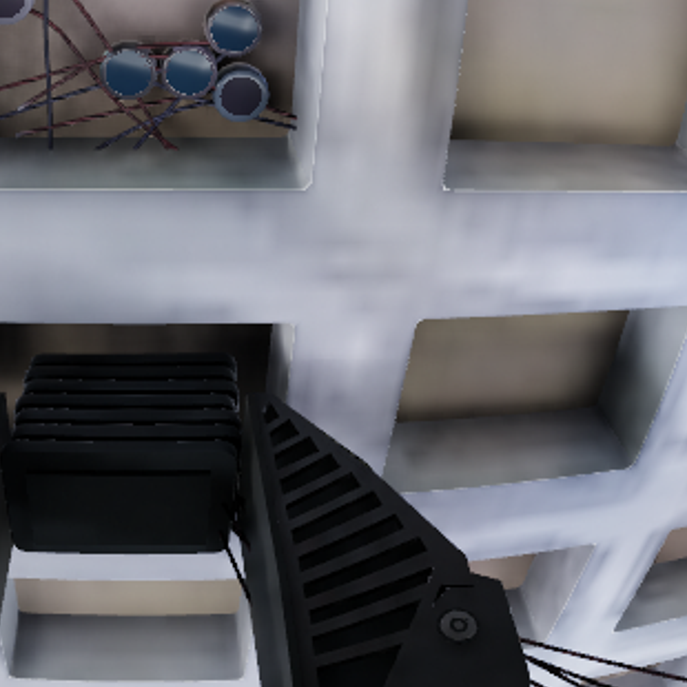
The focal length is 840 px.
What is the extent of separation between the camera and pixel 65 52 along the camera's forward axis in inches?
4.97

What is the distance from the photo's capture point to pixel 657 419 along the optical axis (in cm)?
17.6

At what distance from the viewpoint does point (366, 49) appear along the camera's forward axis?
116 millimetres

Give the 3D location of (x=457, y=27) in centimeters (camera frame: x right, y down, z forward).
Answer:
(1.8, -4.5, 11.7)

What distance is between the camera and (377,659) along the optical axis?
0.098 metres

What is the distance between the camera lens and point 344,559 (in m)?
0.109

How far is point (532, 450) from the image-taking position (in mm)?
186

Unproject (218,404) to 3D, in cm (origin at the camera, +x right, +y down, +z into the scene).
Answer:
(-2.0, 1.0, 13.5)

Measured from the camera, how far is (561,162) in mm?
148

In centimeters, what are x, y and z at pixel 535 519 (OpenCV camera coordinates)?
(4.4, 4.0, 18.6)

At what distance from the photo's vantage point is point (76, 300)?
12.9 centimetres

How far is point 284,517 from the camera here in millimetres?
113

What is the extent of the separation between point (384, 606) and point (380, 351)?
55mm
